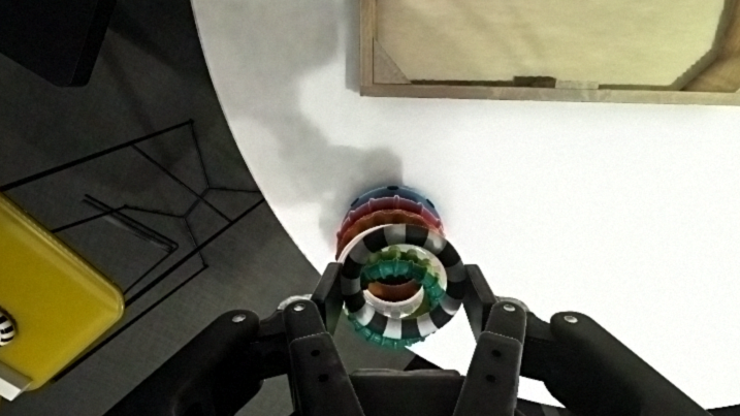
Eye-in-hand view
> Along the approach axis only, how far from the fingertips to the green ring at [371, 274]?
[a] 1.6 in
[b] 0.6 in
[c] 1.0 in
c
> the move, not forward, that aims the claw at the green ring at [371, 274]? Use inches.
0.7 in to the left and 0.6 in down.
